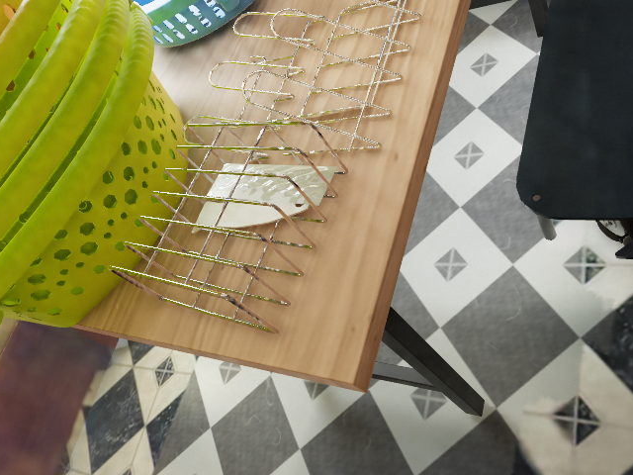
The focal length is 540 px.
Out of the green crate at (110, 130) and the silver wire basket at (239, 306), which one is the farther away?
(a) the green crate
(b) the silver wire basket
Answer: (a)
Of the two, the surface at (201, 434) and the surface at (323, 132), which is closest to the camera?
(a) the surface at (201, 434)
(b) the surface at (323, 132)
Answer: (b)
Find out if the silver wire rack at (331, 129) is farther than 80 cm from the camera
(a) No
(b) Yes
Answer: (a)
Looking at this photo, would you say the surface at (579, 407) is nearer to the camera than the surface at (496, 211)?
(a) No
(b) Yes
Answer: (b)
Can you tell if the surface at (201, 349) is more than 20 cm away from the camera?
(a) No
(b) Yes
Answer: (b)
